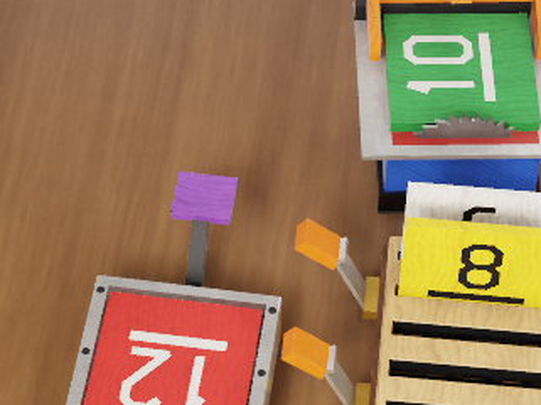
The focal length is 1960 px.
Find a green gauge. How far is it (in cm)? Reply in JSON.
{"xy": [418, 44], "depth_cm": 150.6}
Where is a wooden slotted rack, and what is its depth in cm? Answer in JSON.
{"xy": [450, 375], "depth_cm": 140.6}
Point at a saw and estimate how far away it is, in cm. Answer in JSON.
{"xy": [489, 162], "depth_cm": 147.9}
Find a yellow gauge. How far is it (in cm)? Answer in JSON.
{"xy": [450, 257], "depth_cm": 138.9}
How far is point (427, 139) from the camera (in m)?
1.465
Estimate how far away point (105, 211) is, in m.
1.523
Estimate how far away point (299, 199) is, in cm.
153.0
